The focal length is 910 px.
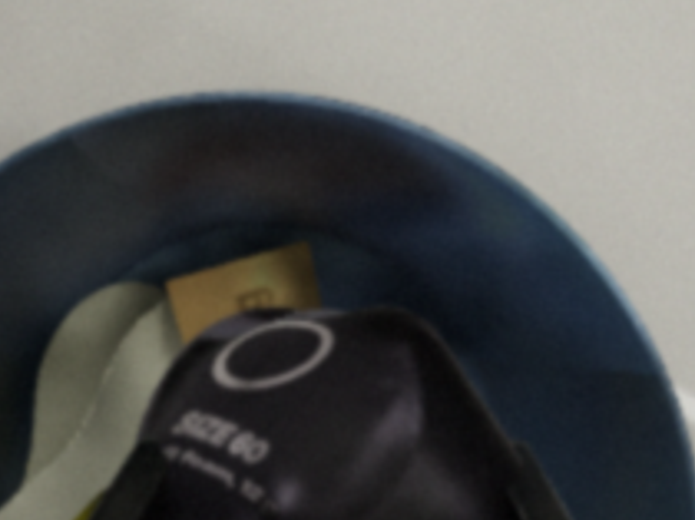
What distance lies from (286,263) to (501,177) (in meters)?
0.08

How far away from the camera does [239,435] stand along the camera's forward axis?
0.13 metres

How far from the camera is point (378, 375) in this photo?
0.431ft

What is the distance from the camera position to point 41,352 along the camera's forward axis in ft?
0.76

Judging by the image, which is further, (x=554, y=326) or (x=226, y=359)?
(x=554, y=326)

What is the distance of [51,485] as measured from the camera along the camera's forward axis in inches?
8.00

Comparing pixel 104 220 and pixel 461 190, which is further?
pixel 104 220

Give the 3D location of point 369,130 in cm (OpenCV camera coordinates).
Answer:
(0.4, -2.6, 17.6)

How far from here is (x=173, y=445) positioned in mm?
140

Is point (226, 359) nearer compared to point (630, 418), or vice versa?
point (226, 359)

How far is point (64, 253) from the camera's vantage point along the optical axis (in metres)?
0.21

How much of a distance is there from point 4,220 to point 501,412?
0.13 m

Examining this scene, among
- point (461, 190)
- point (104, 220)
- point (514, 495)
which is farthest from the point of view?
point (104, 220)

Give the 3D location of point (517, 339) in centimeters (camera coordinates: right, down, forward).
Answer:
(3.9, 1.8, 21.6)

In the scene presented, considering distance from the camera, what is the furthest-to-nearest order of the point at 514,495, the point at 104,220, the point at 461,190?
the point at 104,220, the point at 461,190, the point at 514,495

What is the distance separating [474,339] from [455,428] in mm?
106

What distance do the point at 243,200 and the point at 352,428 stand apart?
4.05 inches

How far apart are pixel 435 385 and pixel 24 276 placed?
113mm

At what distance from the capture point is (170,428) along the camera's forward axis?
143 mm

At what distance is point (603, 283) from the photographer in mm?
176

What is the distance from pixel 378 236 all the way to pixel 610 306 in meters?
0.07

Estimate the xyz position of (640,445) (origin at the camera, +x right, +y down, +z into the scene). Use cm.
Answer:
(5.9, 3.6, 19.0)

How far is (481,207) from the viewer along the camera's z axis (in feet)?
0.61
